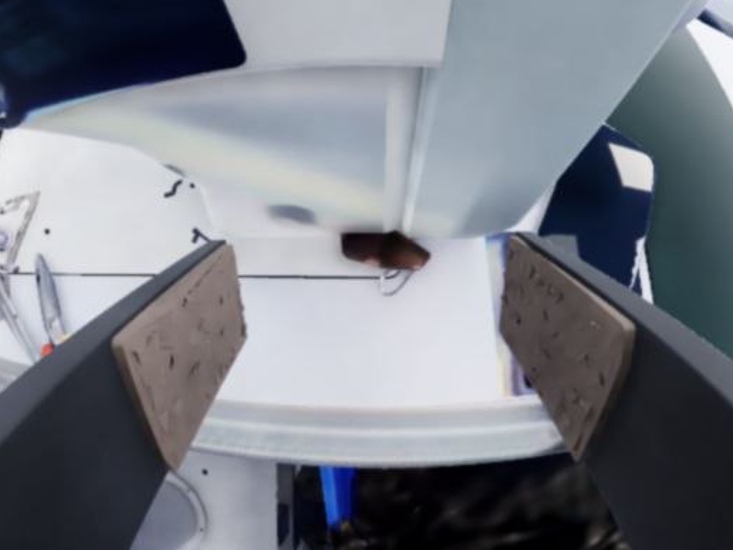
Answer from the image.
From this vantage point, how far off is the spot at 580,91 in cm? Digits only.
9.6
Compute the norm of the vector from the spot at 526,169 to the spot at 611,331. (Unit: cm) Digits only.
12.2
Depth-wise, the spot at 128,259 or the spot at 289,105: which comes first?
spot at 289,105
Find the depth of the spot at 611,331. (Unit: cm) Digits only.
4.1
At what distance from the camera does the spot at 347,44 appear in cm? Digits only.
8.5
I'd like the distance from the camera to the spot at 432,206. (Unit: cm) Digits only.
18.6
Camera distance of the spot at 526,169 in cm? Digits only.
14.6
